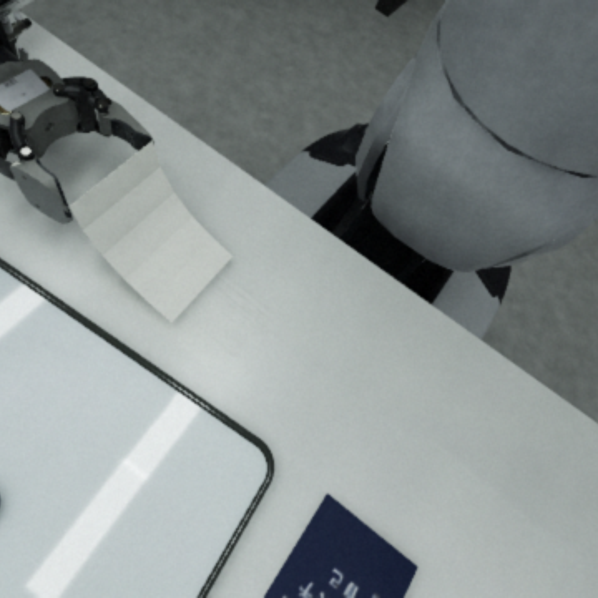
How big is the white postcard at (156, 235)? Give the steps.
Actual size ≈ 13.2 cm
Edges: (108, 174), (200, 292)
Size in pixels = √((200 − 108)² + (292 − 174)²) = 150 px
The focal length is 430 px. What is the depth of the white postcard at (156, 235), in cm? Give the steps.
Distance = focal length × actual size / size in pixels = 430 × 13.2 / 150 = 37.8 cm
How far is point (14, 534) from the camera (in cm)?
31.1
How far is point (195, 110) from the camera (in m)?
1.454
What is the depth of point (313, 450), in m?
0.376
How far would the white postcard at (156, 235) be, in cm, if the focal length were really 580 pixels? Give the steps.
Distance = focal length × actual size / size in pixels = 580 × 13.2 / 150 = 51.0 cm
